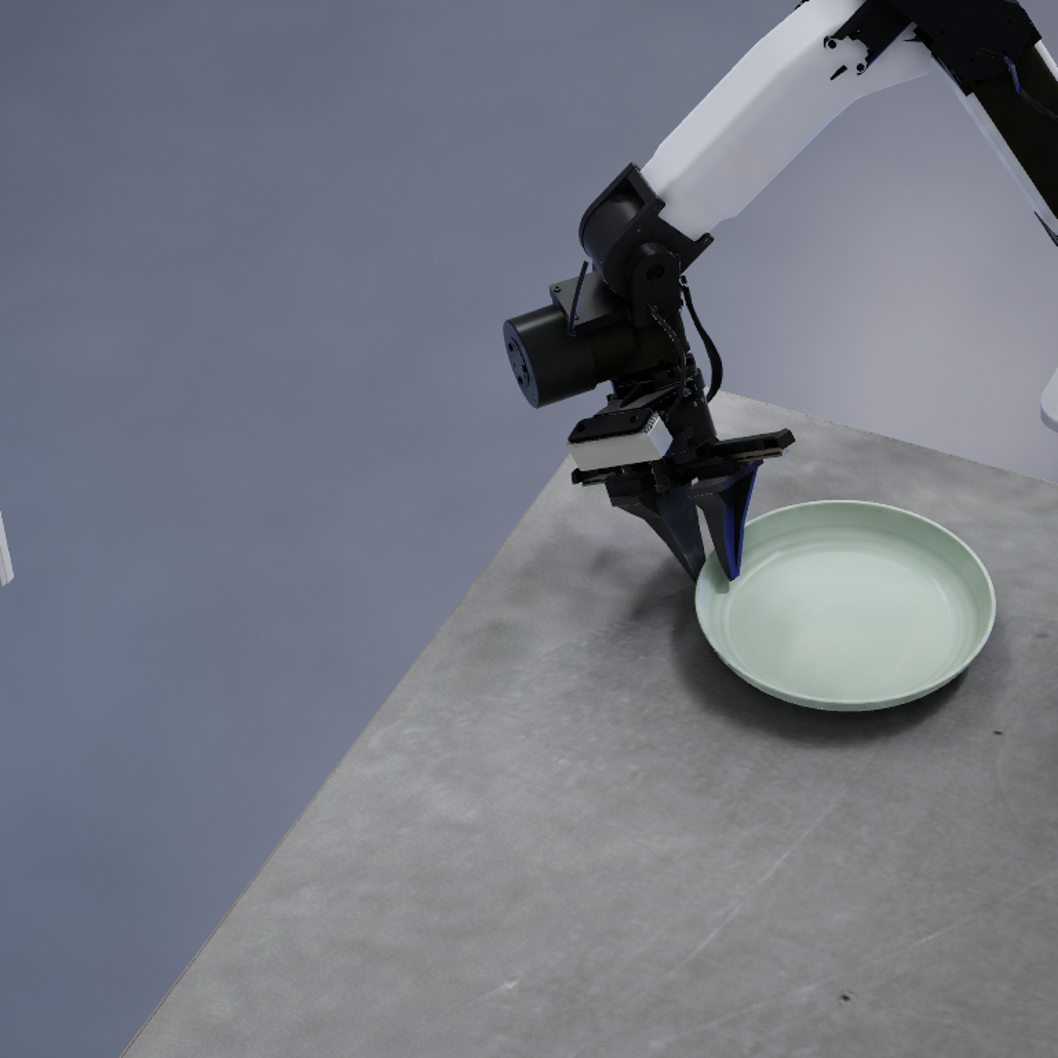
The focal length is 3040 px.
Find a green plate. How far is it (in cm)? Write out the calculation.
Position in the image: (854, 616)
Edge pixels: (696, 605), (996, 605)
Apparent span = 996 - 696 = 300 px
True span ≈ 19.6 cm
Distance = focal length * true span / apparent span = 3040 * 19.6 / 300 = 198.6 cm
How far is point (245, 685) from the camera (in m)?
3.096
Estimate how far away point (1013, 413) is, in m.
3.316
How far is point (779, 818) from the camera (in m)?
1.896
